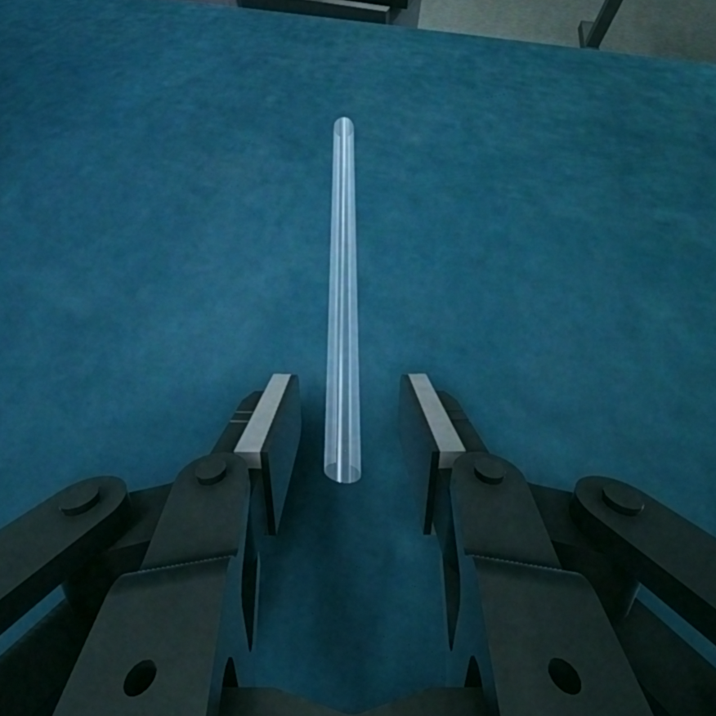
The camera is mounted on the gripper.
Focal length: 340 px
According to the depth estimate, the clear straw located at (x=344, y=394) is 10.9cm from the camera.
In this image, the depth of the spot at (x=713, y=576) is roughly 4.5cm.
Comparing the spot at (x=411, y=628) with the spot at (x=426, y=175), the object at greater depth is the spot at (x=426, y=175).
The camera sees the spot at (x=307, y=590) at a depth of 9.6cm.
